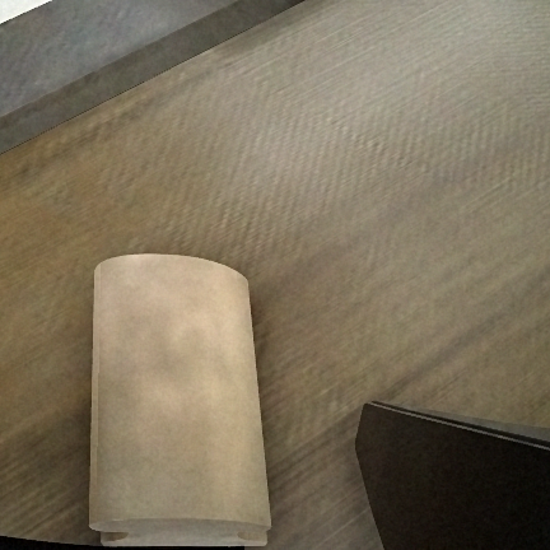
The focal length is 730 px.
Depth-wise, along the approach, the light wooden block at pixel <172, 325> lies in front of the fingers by 1.2 cm.
